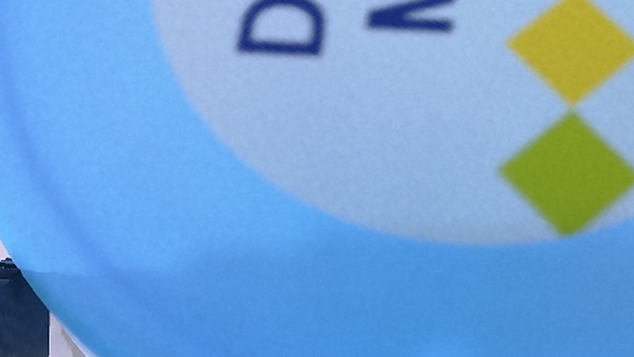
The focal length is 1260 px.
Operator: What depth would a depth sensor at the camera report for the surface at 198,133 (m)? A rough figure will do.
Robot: 0.13
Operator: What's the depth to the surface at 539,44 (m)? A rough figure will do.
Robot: 0.12
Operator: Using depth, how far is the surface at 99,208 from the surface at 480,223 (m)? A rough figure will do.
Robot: 0.04
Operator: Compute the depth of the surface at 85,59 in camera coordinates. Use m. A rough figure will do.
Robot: 0.13
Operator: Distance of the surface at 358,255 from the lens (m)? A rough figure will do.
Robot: 0.12
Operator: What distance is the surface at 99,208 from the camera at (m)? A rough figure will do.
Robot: 0.12
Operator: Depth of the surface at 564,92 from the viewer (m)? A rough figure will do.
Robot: 0.12
